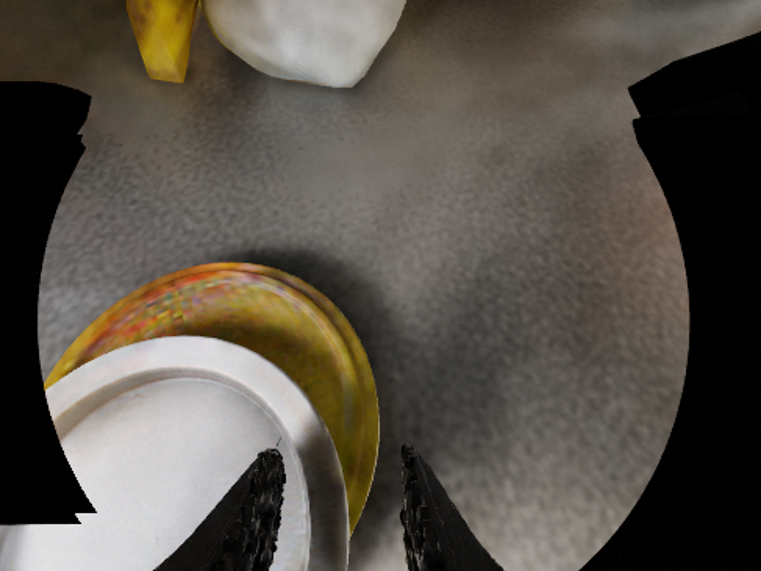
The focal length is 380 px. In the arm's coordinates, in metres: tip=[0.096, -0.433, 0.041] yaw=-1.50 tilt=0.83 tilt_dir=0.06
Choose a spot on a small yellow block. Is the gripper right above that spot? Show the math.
Small yellow block: pixel (157, 38)
Where the gripper would land: (343, 464)
Error right in the image ≈ -0.115 m
Error up in the image ≈ 0.219 m
Image right, in the arm's axes = (cos(yaw), sin(yaw)) = (cos(-1.50), sin(-1.50)) = (0.071, -0.997)
Image up, in the arm's axes = (-sin(yaw), cos(yaw)) = (0.997, 0.071)
Move = error right × image right + error up × image up = -0.115 × (0.071, -0.997) + 0.219 × (0.997, 0.071) = (0.210, 0.130) m
Goal = tip + move = (0.096, -0.433) + (0.210, 0.130) = (0.306, -0.303) m
Distance to move = √(0.210² + 0.130²) = 0.247 m
Lined up (within 0.02 m)? 0.247 ≥ 0.02, so no
